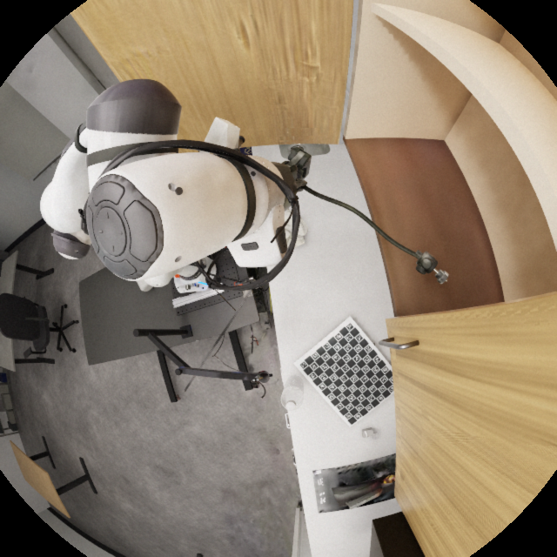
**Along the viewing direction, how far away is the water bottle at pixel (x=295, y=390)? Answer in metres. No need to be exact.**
Around 0.67 meters.

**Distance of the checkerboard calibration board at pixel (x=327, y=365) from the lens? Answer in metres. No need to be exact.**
0.87 meters or so.

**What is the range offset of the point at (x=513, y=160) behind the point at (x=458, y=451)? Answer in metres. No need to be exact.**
I'd say 0.10 meters.

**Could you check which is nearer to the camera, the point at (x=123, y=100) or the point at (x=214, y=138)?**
That's the point at (x=123, y=100).

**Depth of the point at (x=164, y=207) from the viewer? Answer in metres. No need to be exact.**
It's 0.11 meters away.

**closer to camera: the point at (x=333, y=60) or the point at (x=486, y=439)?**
The point at (x=486, y=439) is the nearer one.

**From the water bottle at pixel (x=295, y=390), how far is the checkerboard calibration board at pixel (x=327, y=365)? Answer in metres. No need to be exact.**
My estimate is 0.25 meters.

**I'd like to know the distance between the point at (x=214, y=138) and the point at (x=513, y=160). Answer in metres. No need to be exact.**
They're about 0.58 meters apart.

